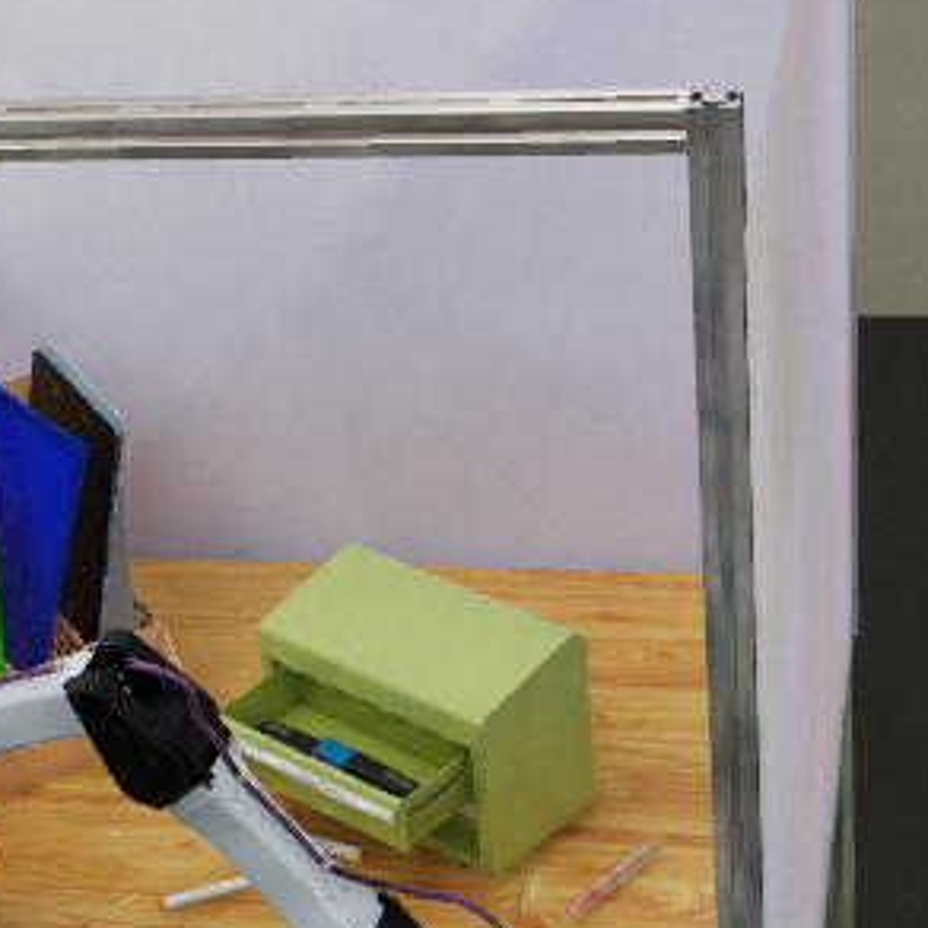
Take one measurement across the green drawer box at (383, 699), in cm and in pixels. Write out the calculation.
Real span ≈ 33.6 cm
Endpoints: (261, 650), (593, 783)
Span in pixels = √((593 − 261)² + (783 − 650)²) = 358 px
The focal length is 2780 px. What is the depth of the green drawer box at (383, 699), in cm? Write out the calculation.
Distance from the camera = focal length × real span / span in pixels = 2780 × 33.6 / 358 = 260.9 cm
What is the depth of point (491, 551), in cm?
301.3
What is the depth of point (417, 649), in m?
2.57
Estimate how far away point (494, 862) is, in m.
2.54
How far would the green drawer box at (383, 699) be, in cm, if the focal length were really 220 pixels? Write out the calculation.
Distance from the camera = focal length × real span / span in pixels = 220 × 33.6 / 358 = 20.6 cm
